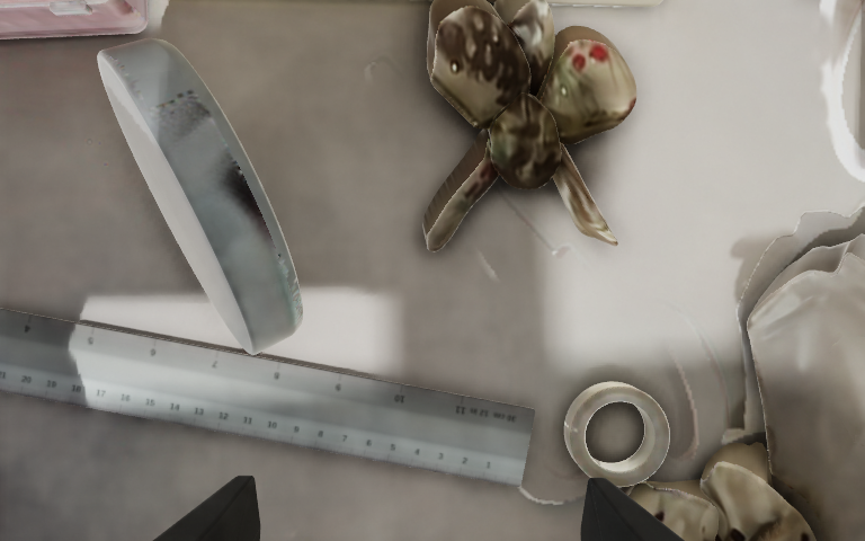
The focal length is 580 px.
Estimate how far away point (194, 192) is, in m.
0.14
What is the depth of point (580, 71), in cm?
23.2
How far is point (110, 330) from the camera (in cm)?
23.3
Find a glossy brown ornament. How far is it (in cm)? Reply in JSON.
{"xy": [592, 96], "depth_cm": 23.3}
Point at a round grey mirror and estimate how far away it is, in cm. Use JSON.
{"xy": [185, 115], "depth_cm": 14.1}
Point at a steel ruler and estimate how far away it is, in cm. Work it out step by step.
Position in the image: (373, 410)
Opposite edges: (253, 438), (268, 358)
Apparent span = √((268 − 253)² + (438 − 358)²) = 81 px
Physical span ≈ 3.3 cm
Depth = focal length × physical span / apparent span = 580 × 3.3 / 81 = 23.6 cm
